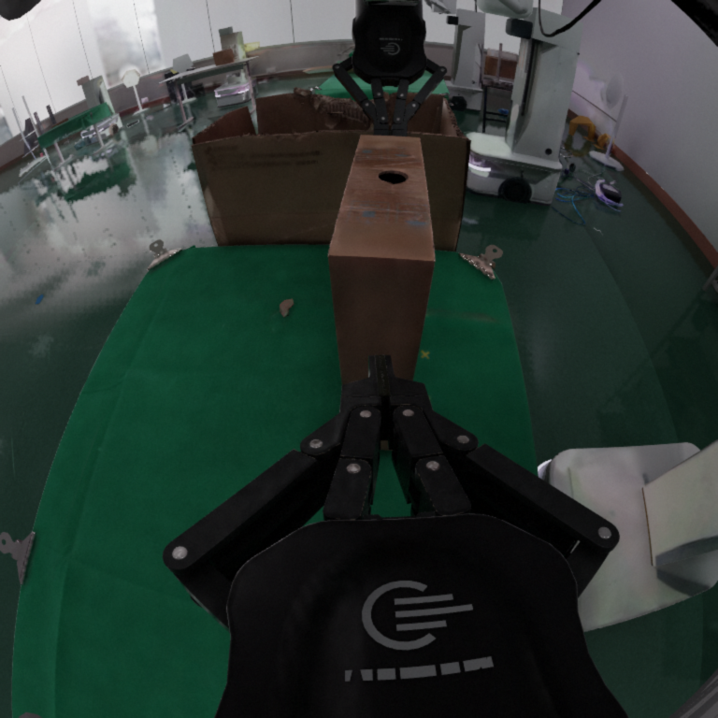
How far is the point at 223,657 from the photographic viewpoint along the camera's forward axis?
0.765ft

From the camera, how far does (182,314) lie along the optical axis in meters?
0.481

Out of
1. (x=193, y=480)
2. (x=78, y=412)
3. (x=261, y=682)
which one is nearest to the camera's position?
(x=261, y=682)

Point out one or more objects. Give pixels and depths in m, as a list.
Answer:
- bulldog clip (21, 552): 0.259 m
- brown cardboard box (389, 191): 0.202 m

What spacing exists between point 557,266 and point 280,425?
180.6 cm

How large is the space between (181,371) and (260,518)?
15.28 inches

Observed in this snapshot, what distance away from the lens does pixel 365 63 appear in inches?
10.35

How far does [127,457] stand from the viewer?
1.152 ft

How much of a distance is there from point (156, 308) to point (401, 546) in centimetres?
54.5

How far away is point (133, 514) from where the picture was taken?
312mm

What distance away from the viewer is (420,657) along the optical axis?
0.130 ft

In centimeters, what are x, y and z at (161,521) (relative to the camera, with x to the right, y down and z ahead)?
(-20.9, 17.2, 31.1)

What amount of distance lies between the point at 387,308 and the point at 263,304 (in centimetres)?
33.6

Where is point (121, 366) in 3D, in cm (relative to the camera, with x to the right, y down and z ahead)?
(-33.6, 1.1, 42.7)

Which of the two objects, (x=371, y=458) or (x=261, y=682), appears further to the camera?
(x=371, y=458)

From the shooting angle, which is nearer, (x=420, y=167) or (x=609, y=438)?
(x=420, y=167)

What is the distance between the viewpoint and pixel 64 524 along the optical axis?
0.959ft

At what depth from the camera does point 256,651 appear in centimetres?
4.7
